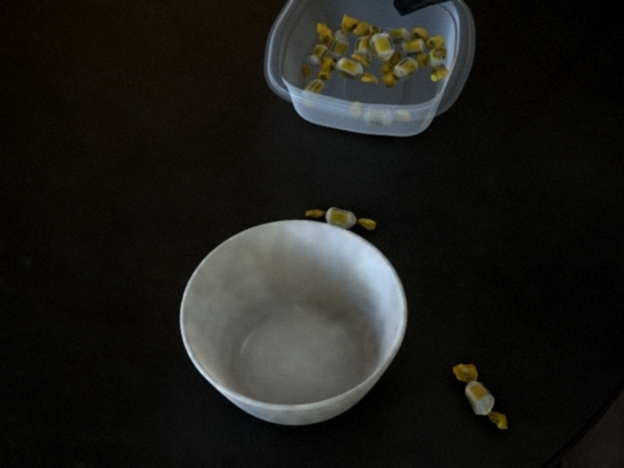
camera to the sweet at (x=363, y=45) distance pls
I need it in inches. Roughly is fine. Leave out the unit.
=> 42
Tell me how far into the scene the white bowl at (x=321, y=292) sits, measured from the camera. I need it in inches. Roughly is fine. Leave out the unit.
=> 35
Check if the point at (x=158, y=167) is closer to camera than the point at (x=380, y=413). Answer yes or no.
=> No
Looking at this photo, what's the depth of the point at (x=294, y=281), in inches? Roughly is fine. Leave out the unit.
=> 35
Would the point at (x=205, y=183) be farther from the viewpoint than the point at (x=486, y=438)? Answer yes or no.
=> Yes
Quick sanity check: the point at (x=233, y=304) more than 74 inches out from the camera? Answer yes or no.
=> No
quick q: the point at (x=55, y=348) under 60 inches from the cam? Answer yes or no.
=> Yes
